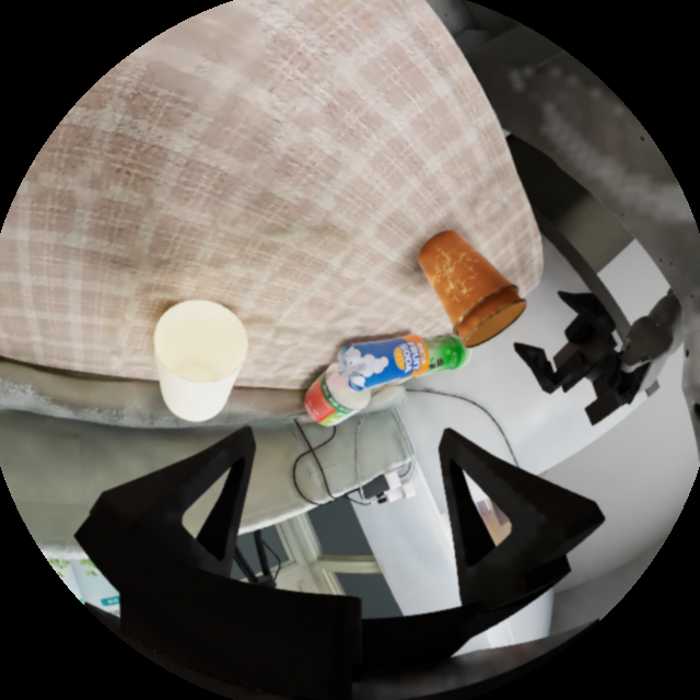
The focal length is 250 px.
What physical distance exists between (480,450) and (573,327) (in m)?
0.305

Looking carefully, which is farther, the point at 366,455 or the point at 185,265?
the point at 366,455

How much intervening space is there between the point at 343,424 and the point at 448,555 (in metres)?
0.539

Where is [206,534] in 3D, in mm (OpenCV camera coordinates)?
(-59, 75, 73)

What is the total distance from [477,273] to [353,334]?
0.610ft

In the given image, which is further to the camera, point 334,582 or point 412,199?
point 334,582

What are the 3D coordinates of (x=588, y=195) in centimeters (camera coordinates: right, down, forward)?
(71.3, -46.2, 41.1)

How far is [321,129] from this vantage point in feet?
0.339

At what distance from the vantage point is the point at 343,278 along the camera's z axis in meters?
0.233

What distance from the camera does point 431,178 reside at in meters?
0.157

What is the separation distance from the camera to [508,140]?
0.567 m

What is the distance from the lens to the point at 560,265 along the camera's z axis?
462 millimetres

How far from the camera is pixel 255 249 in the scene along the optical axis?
0.548ft

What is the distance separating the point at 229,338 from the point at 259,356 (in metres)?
0.082

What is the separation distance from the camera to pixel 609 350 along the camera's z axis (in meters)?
0.188

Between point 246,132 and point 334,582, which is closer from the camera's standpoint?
point 246,132

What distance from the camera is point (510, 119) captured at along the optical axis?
21.6cm
